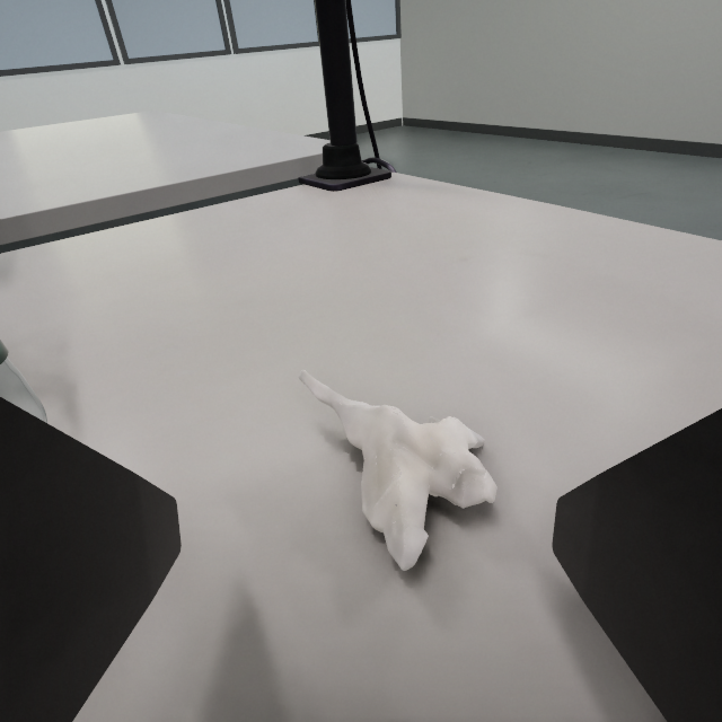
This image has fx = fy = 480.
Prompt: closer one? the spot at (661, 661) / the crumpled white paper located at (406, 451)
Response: the spot at (661, 661)

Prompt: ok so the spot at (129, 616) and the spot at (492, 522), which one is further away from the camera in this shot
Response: the spot at (492, 522)

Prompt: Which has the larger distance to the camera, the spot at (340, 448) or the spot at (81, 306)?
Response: the spot at (81, 306)

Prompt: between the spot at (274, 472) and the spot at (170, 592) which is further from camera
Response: the spot at (274, 472)

